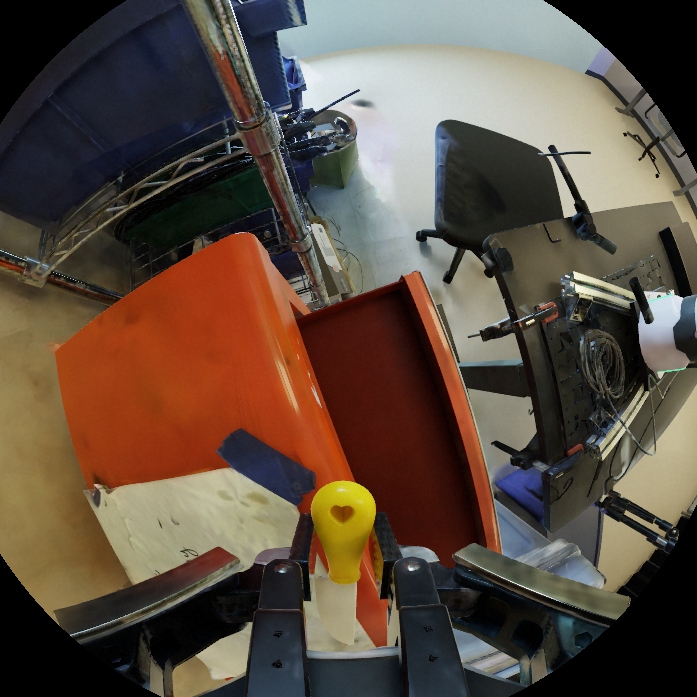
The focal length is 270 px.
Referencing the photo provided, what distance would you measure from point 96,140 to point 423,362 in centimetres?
41.7

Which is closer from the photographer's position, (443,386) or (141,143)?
(141,143)

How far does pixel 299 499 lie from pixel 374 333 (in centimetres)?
22.2

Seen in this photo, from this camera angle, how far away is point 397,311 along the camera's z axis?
0.332 metres

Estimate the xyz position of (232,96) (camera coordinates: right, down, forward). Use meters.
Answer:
(-0.077, -0.172, 0.118)

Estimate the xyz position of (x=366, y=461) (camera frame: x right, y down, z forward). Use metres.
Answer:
(0.023, 0.140, 0.321)

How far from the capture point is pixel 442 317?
104.4cm

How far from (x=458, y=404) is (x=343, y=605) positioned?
9.33 inches

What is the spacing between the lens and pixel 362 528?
0.093 meters

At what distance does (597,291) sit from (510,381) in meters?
0.306

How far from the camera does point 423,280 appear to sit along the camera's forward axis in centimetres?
29.8

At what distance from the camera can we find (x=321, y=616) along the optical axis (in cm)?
9.9

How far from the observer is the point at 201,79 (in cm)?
11.3

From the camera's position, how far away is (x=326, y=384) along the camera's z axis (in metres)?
0.328

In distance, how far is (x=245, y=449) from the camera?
0.151 meters

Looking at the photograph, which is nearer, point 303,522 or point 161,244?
point 303,522

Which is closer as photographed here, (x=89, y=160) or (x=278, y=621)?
(x=278, y=621)
